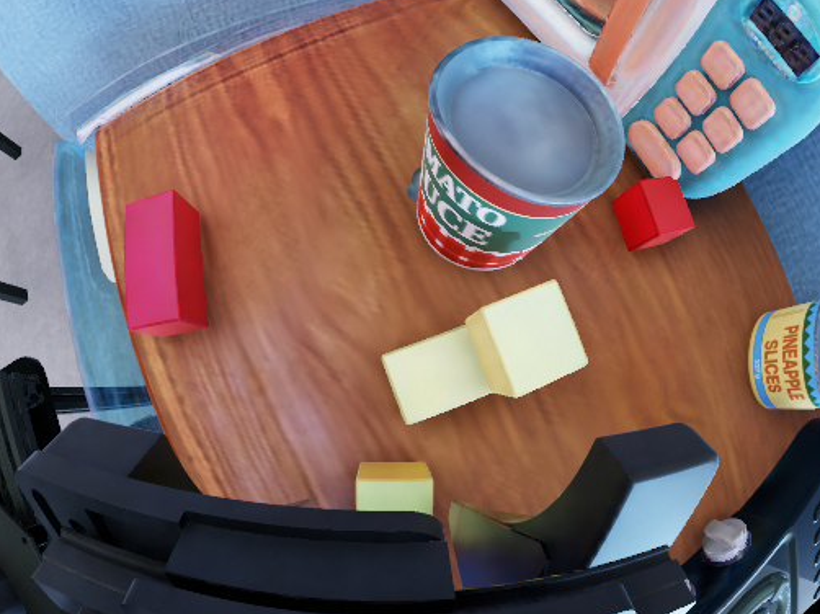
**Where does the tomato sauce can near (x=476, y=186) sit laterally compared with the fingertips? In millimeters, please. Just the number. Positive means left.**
-29

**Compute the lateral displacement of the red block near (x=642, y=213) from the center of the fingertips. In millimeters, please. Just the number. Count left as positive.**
-129

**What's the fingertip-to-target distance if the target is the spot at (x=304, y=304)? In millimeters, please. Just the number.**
97

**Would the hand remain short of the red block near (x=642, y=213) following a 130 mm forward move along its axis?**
No.

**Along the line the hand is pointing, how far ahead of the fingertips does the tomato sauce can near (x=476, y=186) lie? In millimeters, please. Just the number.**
8

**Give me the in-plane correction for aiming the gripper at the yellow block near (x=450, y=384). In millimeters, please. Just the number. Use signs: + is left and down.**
-26, -51

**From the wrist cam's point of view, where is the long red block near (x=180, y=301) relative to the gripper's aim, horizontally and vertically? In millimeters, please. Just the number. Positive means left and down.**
84, -78

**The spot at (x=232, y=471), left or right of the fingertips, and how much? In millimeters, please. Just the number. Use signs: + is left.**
70

